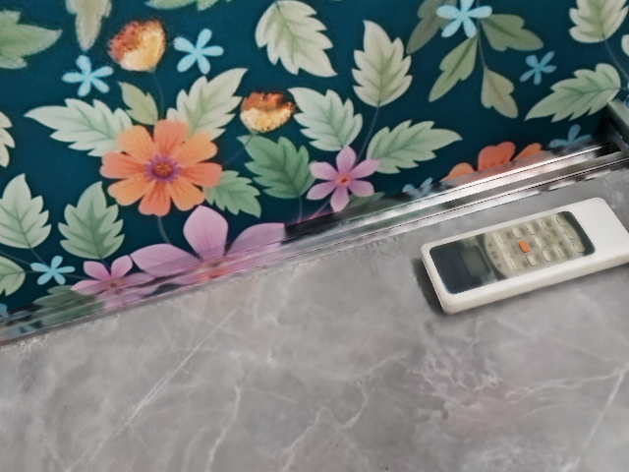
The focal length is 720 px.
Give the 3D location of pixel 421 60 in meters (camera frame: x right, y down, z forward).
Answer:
(0.078, -0.129, 0.527)

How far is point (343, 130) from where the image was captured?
556mm

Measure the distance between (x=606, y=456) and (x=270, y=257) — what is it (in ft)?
0.917

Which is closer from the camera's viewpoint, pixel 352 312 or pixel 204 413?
pixel 204 413

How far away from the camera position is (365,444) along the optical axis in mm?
431

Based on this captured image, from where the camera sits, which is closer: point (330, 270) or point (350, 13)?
point (350, 13)

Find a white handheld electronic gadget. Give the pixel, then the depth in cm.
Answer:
(573, 251), 47.7 cm

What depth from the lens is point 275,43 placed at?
19.44 inches

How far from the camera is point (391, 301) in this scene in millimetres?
499

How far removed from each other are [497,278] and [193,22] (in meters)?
0.261

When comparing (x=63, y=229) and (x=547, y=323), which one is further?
(x=63, y=229)

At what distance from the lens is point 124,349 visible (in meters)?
0.515

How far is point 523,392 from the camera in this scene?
0.434 metres

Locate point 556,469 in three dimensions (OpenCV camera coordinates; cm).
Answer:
(13.5, 13.0, 39.9)

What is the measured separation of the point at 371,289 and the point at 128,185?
0.200 meters

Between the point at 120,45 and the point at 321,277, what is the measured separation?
0.692 ft

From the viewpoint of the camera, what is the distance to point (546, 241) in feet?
1.597

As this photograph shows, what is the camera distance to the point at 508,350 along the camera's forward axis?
456mm
